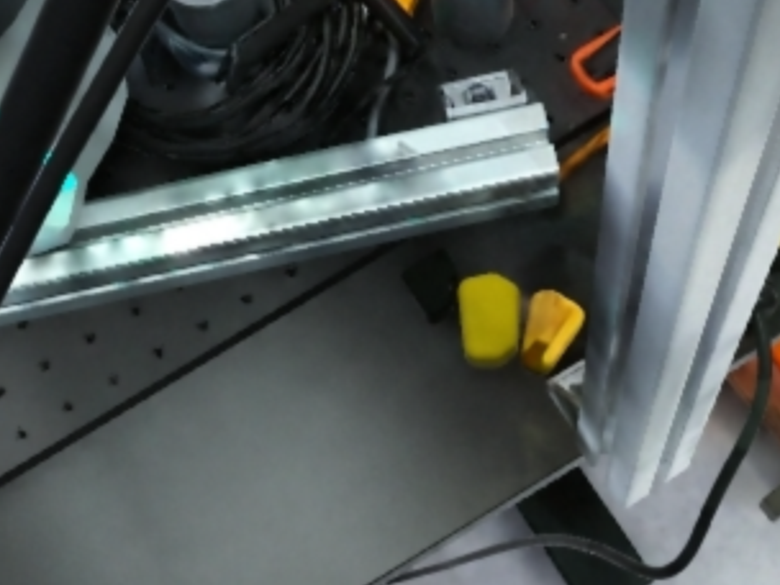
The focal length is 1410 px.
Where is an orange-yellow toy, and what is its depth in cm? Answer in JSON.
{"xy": [547, 311], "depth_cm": 67.6}
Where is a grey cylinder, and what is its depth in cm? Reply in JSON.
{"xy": [470, 14], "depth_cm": 70.4}
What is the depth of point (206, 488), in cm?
67.4
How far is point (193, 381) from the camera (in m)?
0.694
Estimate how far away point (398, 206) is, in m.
0.663
